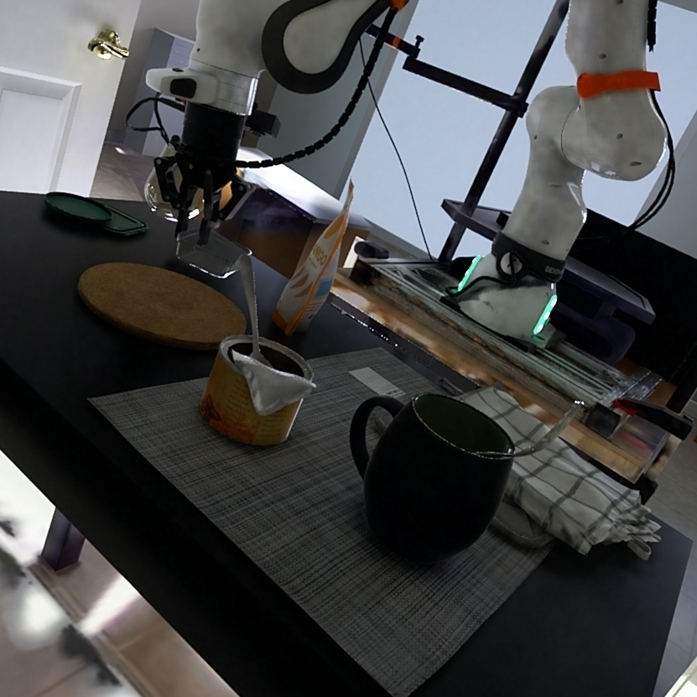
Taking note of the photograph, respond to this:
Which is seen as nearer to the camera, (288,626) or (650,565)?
(288,626)

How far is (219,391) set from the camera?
0.57 m

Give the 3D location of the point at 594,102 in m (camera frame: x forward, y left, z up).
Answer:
(0.928, -0.344, 0.344)

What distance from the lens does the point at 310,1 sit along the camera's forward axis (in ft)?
2.39

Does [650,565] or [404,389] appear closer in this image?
[650,565]

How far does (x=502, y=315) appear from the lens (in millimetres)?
1069

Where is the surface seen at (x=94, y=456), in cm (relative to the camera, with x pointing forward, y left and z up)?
(50.2, 18.7, -7.9)

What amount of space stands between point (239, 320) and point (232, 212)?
0.20 meters

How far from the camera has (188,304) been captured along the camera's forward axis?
76.2 centimetres

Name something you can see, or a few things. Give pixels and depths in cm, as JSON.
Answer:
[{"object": "round cork mat", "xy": [178, 299], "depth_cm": 76.6}, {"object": "dark mug", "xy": [413, 484], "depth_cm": 48.2}, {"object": "opened can", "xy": [241, 408], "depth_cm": 56.0}, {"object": "white checkered cloth", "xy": [556, 470], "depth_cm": 68.8}]

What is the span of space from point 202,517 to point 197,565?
0.03m

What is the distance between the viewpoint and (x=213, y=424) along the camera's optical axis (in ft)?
1.88

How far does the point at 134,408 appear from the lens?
55.8cm

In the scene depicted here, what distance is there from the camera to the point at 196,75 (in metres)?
0.80

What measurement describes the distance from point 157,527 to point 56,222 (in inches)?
20.78

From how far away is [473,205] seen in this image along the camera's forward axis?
4.477ft

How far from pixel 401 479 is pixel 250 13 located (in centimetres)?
59.9

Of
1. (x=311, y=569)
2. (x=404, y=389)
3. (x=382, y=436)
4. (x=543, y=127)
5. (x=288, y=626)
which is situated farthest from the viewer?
(x=543, y=127)
